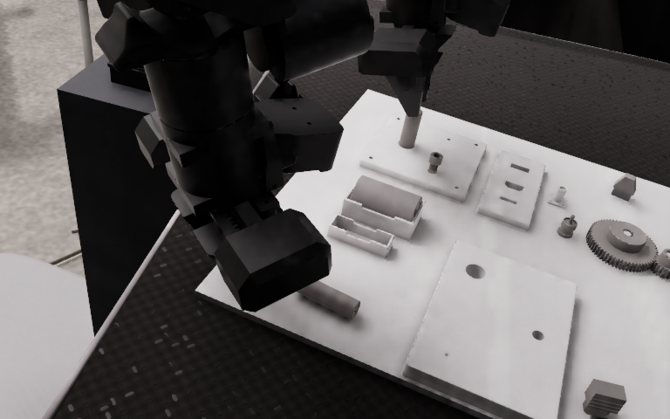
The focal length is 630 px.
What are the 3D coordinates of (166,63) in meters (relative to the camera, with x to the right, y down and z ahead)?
(-0.087, -0.075, 0.326)

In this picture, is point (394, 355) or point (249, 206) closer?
point (249, 206)

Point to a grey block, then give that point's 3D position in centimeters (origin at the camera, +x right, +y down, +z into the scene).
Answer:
(605, 399), at (18.3, 12.8, 42.7)

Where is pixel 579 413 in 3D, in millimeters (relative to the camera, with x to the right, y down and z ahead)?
(171, 142, 443)

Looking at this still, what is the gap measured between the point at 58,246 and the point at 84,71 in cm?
99.0

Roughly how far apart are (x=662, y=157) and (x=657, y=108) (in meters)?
0.133

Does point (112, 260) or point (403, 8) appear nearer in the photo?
point (403, 8)

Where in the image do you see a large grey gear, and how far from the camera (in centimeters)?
[613,237], 57.7 centimeters

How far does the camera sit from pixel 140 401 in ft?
1.344

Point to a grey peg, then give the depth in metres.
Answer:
[410, 133], 0.650 metres

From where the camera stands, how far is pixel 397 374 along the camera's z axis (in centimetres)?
44.7

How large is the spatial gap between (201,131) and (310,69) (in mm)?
73

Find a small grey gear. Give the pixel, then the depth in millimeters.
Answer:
(659, 261), 569 millimeters

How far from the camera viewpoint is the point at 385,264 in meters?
0.533

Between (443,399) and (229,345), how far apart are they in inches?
6.12

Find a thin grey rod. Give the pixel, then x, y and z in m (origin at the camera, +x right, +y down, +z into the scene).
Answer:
(331, 296), at (-0.003, 0.065, 0.477)

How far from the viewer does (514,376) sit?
1.452 ft

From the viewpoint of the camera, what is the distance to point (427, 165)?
25.31 inches

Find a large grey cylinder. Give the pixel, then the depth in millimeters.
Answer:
(401, 199), 553 millimeters

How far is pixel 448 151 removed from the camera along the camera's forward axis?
669 millimetres

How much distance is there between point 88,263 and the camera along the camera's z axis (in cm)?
84.8

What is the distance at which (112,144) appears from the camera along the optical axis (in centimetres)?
71.3
